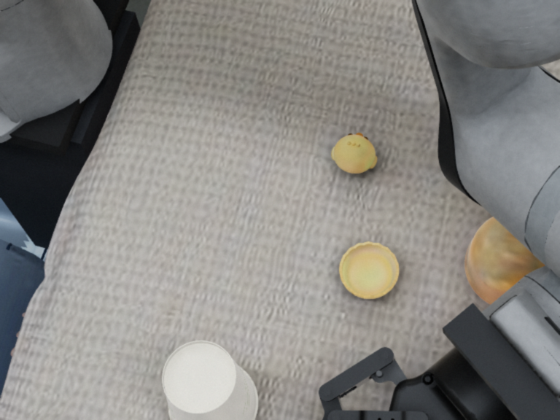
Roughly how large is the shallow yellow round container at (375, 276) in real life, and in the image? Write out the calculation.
Actual span ≈ 4.7 cm
Edge pixels: (339, 270), (398, 270)
Span in pixels = 398 − 339 = 59 px
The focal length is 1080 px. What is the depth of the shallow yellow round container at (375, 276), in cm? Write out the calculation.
Depth = focal length × actual span ÷ span in pixels = 1080 × 4.7 ÷ 59 = 86.0 cm
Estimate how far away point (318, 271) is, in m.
0.877
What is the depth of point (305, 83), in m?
0.948
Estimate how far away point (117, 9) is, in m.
0.974
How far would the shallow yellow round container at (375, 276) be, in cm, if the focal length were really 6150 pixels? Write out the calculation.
Depth = focal length × actual span ÷ span in pixels = 6150 × 4.7 ÷ 59 = 489.9 cm
